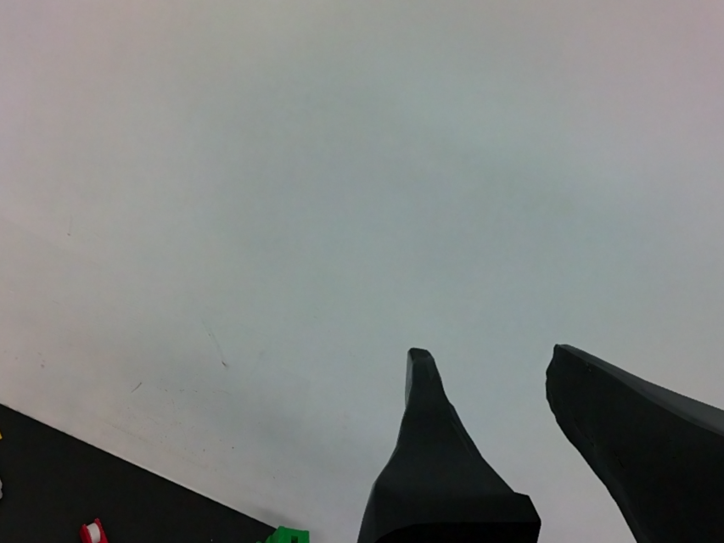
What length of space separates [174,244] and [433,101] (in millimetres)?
379

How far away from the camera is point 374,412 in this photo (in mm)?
540

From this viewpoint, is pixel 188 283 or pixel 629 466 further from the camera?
pixel 188 283

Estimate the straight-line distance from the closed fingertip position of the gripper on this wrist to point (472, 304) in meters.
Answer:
0.386

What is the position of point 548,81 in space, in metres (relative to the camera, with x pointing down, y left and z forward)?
(-0.217, -0.212, 0.420)

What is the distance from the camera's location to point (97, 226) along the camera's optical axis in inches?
18.59

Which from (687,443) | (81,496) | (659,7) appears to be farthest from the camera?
(81,496)

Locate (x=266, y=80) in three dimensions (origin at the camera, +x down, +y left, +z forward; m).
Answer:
(-0.227, 0.114, 0.423)

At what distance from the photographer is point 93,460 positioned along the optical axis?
1.780 feet

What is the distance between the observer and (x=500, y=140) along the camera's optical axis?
437mm

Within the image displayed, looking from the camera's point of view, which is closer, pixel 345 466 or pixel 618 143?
pixel 618 143

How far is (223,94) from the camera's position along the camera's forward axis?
42.8 centimetres

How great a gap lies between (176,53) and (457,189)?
0.374m

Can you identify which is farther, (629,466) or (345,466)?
(345,466)

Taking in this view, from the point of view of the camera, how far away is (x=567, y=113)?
429mm

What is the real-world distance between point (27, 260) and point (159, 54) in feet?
1.119

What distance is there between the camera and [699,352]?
0.504 meters

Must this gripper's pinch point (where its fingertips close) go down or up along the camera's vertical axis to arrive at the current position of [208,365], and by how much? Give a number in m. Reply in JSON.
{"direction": "down", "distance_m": 0.106}

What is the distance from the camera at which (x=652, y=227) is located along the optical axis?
1.515 ft

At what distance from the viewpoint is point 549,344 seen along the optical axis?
1.658ft

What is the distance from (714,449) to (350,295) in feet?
1.411

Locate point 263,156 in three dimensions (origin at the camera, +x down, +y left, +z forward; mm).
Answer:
(-144, 124, 446)

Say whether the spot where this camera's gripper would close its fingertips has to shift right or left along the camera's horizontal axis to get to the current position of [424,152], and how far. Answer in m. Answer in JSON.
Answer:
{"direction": "right", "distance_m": 0.033}

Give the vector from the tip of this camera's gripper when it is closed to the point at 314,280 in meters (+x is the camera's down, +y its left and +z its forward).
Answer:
(-0.021, 0.108, 0.366)

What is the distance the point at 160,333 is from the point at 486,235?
475 millimetres

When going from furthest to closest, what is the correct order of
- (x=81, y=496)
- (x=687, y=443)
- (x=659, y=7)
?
(x=81, y=496) > (x=659, y=7) > (x=687, y=443)

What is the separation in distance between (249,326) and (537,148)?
1.440ft
